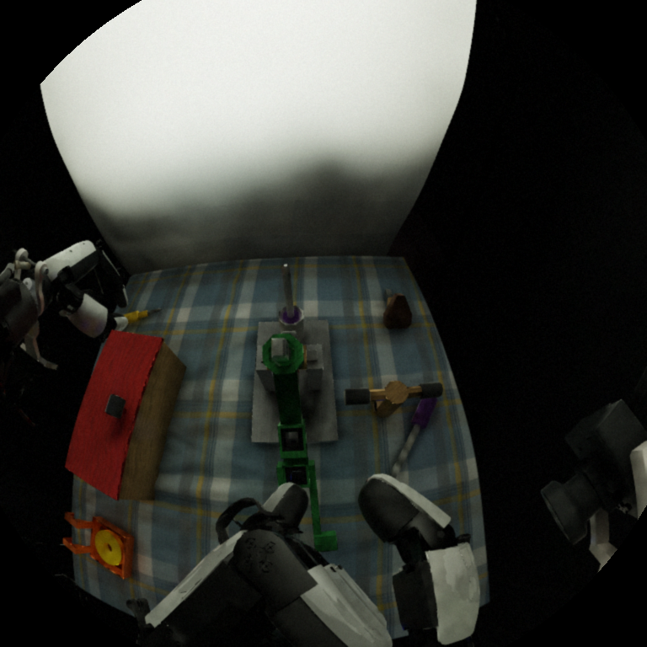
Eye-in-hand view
larger camera distance the purple-handled rod at (426, 411) or pixel (302, 478): the purple-handled rod at (426, 411)
less depth (the seat at (397, 314) vs the box at (123, 413)): the box
viewer distance to the handlebar at (386, 398): 8 in
camera proximity pixel (176, 395) vs pixel (381, 549): pixel (381, 549)
the basket at (126, 536) z-depth: 6 in
Euclidean distance pixel (458, 455) to the basket at (126, 536): 15 in
pixel (319, 407) depth estimate: 10 in
